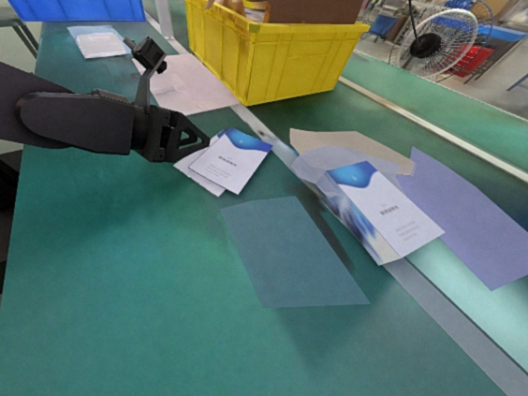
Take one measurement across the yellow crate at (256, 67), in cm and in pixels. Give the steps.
Real span ≈ 53.0 cm
Opposite edges: (189, 39), (341, 72)
Span in the image = sqrt((341 - 189)^2 + (72 - 39)^2) = 156 px
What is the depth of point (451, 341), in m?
0.193
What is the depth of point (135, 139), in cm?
20.8
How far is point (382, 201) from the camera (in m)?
0.259
